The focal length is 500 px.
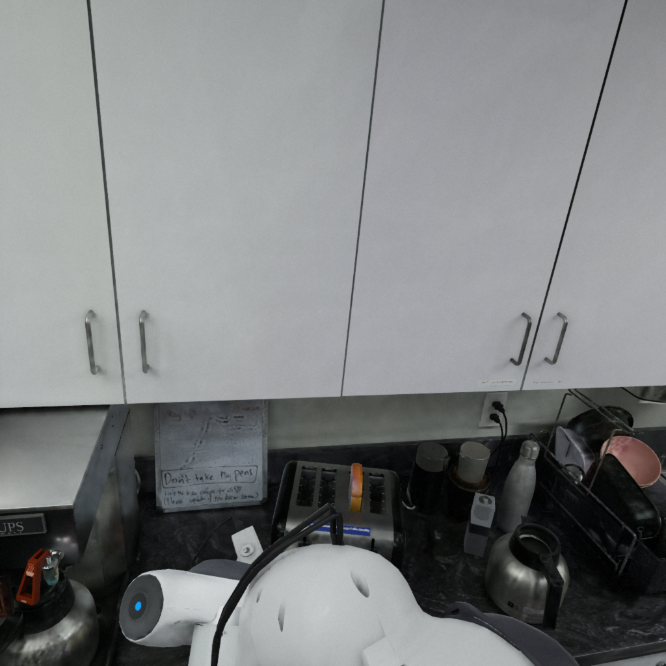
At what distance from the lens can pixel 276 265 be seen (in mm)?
844

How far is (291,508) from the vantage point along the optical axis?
1.057 meters

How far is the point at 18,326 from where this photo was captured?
2.614ft

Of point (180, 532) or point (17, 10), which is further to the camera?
point (180, 532)

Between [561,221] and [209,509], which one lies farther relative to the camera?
[209,509]

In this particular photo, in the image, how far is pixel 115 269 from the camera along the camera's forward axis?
0.792 metres

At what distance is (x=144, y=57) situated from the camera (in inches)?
26.99

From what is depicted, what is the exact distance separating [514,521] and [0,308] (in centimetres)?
122.1

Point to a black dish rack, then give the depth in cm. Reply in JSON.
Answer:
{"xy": [553, 480], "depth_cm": 134.6}

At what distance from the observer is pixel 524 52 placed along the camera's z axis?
30.99 inches

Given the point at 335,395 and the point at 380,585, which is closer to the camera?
the point at 380,585

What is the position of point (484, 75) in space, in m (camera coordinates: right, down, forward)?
(0.240, -0.409, 0.789)

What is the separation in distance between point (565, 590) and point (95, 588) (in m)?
0.971

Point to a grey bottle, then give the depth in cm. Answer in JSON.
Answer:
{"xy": [520, 492], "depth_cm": 124.1}

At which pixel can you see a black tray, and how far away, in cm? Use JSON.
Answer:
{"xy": [637, 514], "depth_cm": 109.9}

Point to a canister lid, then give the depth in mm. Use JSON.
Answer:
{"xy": [425, 453], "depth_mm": 1306}

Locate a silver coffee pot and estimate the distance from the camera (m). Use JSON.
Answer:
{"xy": [515, 589], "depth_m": 1.040}

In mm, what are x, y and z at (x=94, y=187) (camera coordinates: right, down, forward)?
(-354, -216, 738)

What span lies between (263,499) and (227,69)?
1019 mm

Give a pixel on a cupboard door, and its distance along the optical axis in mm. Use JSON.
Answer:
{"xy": [226, 125], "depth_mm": 741}

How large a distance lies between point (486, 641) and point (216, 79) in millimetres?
737

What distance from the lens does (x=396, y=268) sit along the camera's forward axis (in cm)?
89.2

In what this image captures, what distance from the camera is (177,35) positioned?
683 millimetres
